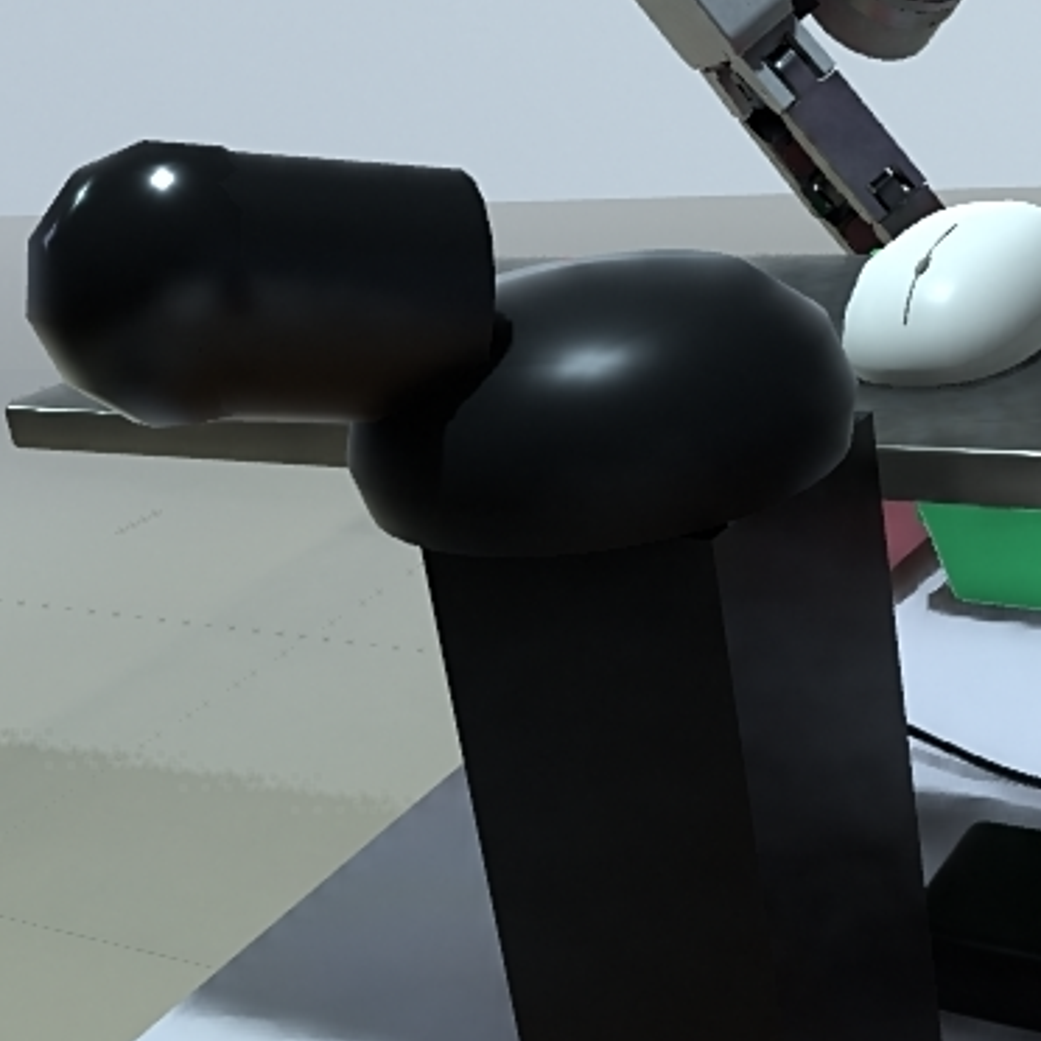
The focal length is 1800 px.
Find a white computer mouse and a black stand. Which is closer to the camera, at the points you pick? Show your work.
White computer mouse: at (910, 292), depth ≈ 49.9 cm
Black stand: at (647, 395), depth ≈ 38.0 cm
Comparison: 38.0 < 49.9
Answer: black stand
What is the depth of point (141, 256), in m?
0.35
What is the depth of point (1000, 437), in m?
0.45
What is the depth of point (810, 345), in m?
0.41
